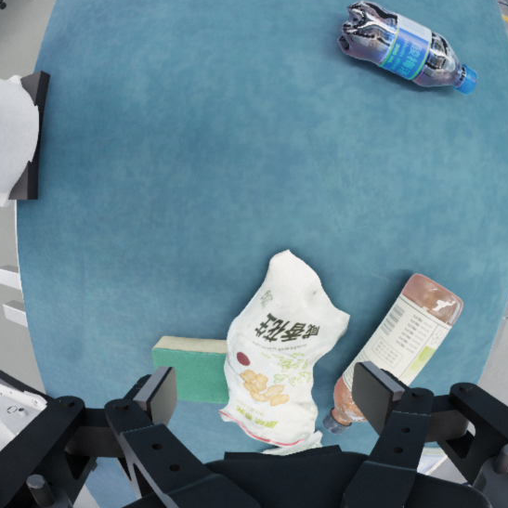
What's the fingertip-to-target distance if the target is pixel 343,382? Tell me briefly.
About 167 mm from pixel 343,382.
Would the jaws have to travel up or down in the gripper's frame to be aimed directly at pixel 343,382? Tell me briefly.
Shift down.
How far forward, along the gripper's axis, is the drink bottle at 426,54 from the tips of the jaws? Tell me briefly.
35 mm ahead.
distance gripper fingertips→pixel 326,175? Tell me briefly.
192 mm in a straight line.
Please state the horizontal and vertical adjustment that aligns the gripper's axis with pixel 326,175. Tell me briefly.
It's 67 mm right and 135 mm up.
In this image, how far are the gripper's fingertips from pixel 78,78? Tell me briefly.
That's about 367 mm.
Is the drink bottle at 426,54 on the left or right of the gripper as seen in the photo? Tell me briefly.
Right.
